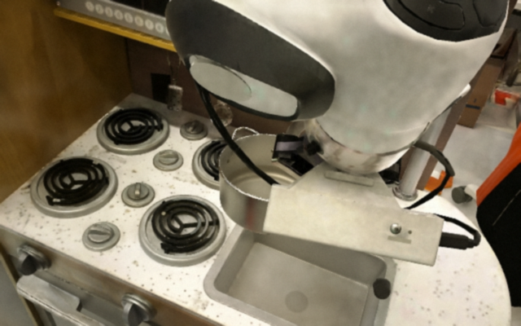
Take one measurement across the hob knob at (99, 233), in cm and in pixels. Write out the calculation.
Actual span ≈ 3.6 cm
Edges: (87, 233), (112, 233)
Span in the image = 112 - 87 = 25 px
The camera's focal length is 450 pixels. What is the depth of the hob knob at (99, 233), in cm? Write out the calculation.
Distance = focal length × actual span / span in the image = 450 × 3.6 / 25 = 64.8 cm
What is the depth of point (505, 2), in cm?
20.4
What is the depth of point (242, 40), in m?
0.228
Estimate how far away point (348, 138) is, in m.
0.295
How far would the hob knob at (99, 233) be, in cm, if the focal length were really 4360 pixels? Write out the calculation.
Distance = focal length × actual span / span in the image = 4360 × 3.6 / 25 = 627.8 cm
